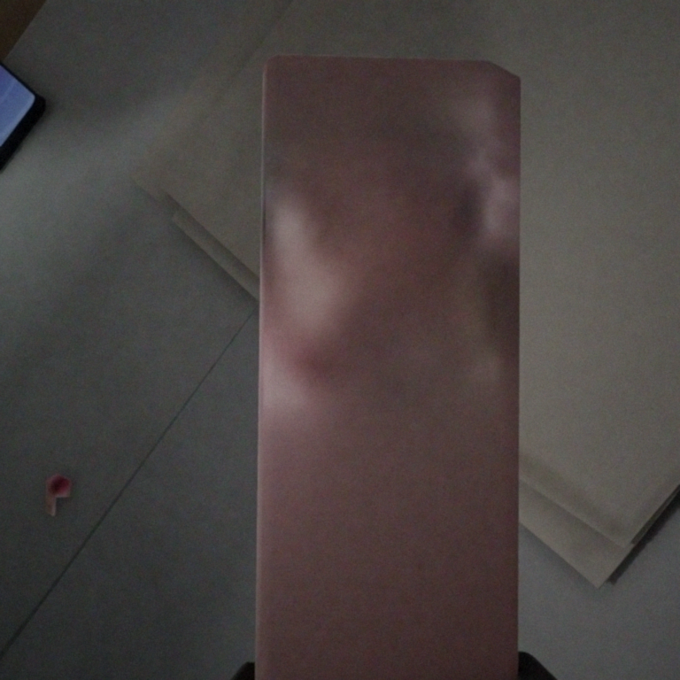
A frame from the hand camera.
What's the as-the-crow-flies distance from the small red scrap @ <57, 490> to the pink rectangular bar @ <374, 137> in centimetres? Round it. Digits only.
29
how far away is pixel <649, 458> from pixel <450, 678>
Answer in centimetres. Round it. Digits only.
13
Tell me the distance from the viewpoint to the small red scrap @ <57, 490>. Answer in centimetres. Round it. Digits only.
35
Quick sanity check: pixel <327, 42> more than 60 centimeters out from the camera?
no
